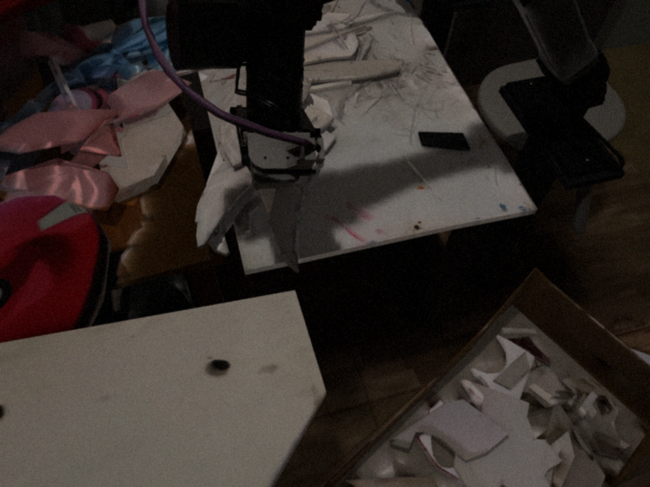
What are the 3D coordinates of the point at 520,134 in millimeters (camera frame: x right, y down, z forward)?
(387, -217, 1033)

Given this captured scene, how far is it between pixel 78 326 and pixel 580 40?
0.69 meters

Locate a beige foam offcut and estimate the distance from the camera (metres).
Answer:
[355, 73], 0.886 metres

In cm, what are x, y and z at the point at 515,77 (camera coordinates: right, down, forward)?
(41.2, -36.0, 112.8)

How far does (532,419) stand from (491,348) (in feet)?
0.48

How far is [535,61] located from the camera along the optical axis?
1.16 meters

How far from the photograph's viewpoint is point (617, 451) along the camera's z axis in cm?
91.3

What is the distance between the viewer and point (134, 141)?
0.81 meters

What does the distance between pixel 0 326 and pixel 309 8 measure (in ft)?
1.53

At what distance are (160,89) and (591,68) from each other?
63.7 cm

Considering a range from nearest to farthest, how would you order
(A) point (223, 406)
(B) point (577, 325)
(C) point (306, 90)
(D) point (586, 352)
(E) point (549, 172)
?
1. (A) point (223, 406)
2. (C) point (306, 90)
3. (E) point (549, 172)
4. (B) point (577, 325)
5. (D) point (586, 352)

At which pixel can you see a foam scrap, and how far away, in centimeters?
(583, 411), 93.5 centimeters

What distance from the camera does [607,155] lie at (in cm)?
80.7

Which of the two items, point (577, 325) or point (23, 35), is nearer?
point (23, 35)

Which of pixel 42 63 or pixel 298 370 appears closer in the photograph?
pixel 298 370

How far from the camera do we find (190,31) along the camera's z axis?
1.456 feet

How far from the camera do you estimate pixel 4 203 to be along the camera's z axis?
66.6cm

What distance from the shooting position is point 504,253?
3.658 feet

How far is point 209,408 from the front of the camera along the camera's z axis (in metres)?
0.47

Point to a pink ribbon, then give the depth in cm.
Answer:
[72,129], 75.2 cm
